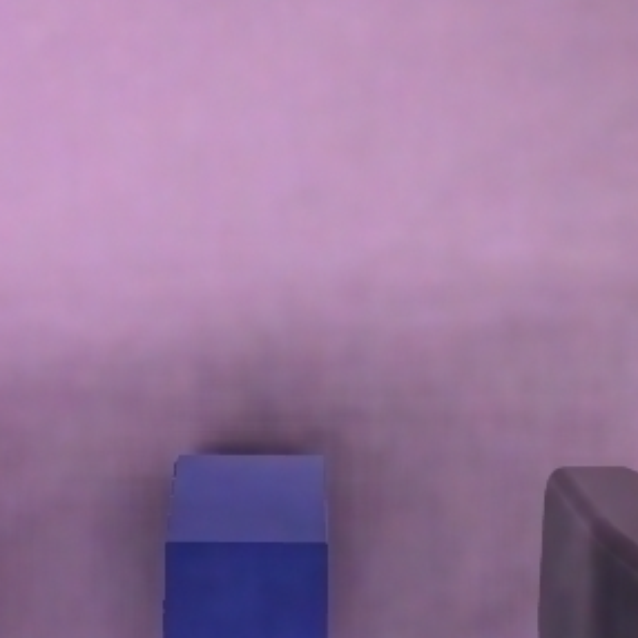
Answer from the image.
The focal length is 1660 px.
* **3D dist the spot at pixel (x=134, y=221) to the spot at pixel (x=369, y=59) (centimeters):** 2.1
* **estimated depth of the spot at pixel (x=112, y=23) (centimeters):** 12.2
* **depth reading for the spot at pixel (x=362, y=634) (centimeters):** 11.6
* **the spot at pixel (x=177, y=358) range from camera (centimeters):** 11.8
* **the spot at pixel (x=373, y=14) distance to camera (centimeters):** 12.2
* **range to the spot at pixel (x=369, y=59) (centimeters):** 12.2
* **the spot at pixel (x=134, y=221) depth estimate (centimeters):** 12.0
